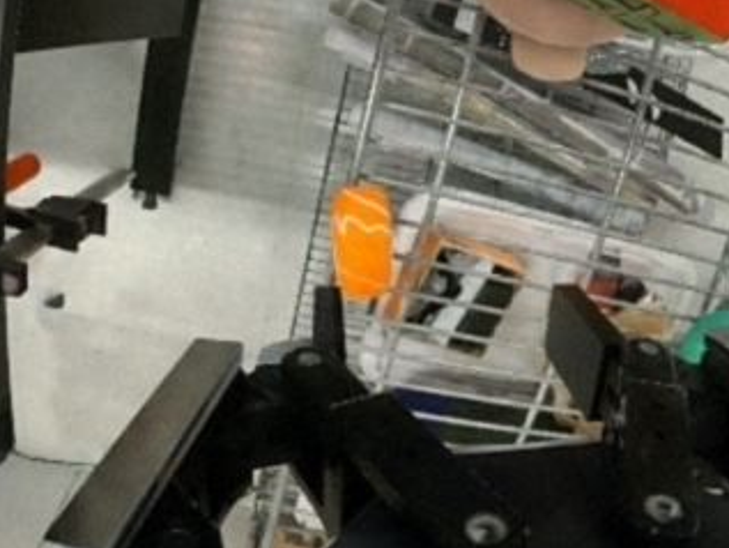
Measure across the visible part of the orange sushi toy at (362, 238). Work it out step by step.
Actual span ≈ 5.9 cm
Edges: (359, 186), (367, 298)
Span in pixels = √((367 − 359)² + (298 − 186)²) = 112 px
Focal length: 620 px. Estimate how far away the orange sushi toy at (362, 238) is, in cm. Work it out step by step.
Depth = focal length × actual span ÷ span in pixels = 620 × 5.9 ÷ 112 = 32.7 cm
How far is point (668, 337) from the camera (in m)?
0.810
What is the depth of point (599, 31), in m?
0.259
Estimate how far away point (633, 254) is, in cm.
76.5
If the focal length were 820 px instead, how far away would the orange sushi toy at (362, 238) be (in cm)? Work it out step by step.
Depth = focal length × actual span ÷ span in pixels = 820 × 5.9 ÷ 112 = 43.2 cm
